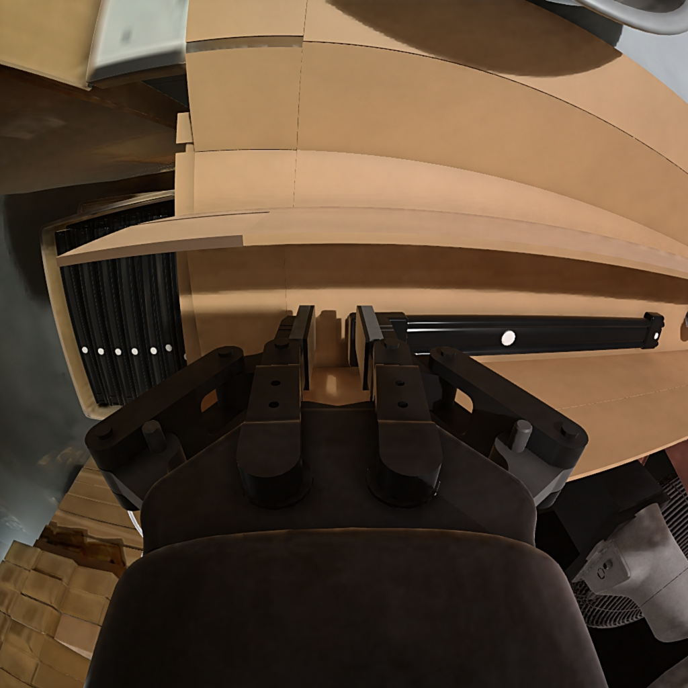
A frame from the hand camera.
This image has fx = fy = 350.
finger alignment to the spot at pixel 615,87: right: 16.5 centimeters, up: 14.6 centimeters
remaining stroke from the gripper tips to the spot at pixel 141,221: 28.6 centimeters
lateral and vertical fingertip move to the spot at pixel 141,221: left: 25.8 centimeters, up: 3.4 centimeters
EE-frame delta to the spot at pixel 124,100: left: 17.0 centimeters, up: 15.3 centimeters, forward: 12.4 centimeters
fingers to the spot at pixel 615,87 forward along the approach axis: 3.1 centimeters
